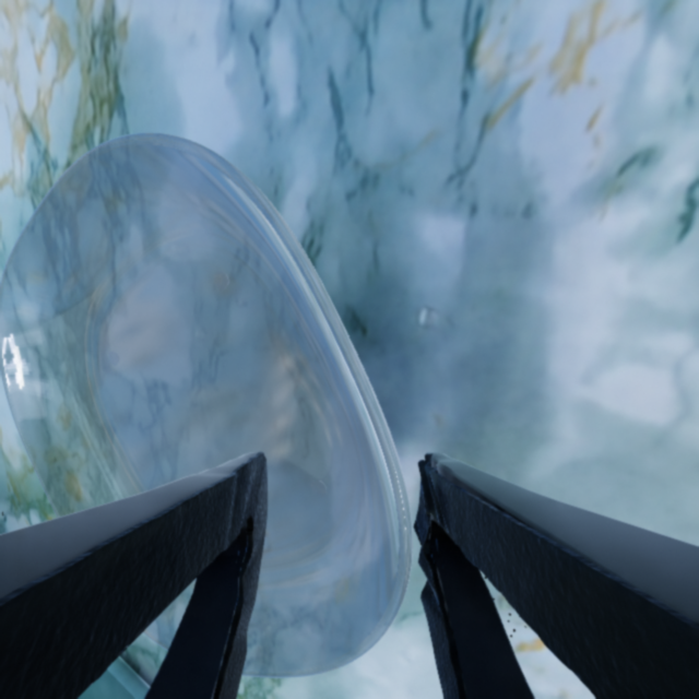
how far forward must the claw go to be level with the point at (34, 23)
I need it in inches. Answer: Around 3.0 in
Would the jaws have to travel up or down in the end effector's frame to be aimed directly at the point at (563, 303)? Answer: Up
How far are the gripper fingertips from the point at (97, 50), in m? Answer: Around 0.141 m
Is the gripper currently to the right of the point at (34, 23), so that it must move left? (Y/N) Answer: Y
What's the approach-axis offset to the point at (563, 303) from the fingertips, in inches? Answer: Around 0.2 in
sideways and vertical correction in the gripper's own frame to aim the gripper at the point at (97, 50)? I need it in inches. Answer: 2.9 in left, 4.1 in up
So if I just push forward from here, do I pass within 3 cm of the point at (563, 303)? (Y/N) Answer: N
